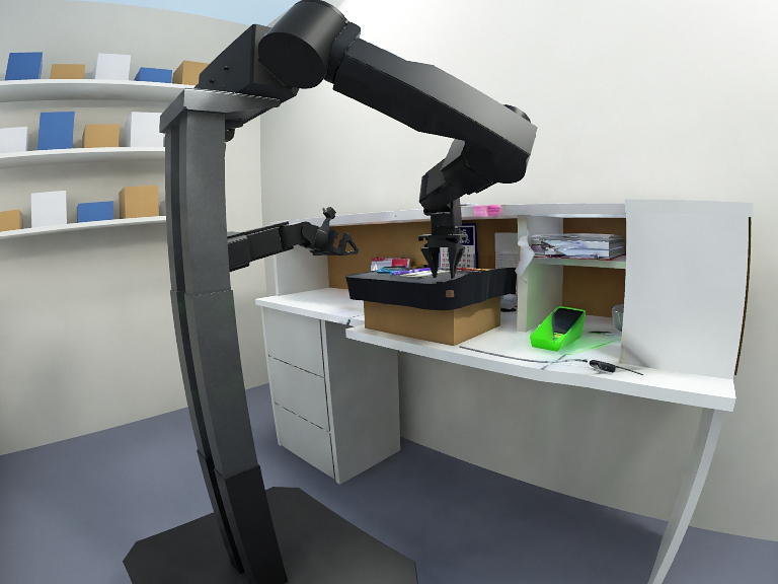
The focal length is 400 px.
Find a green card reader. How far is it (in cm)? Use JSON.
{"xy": [562, 318], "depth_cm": 92.9}
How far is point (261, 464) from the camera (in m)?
1.68
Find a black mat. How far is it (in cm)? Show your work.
Position in the image: (362, 287)
Edges: (348, 291), (515, 288)
Size in the image = sqrt((515 - 348)**2 + (291 - 288)**2) = 167 px
Physical size ~ 45.9 cm
Depth = focal length * physical size / size in the image = 400 * 45.9 / 167 = 109.9 cm
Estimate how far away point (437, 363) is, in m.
1.73
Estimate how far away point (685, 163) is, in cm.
94.2
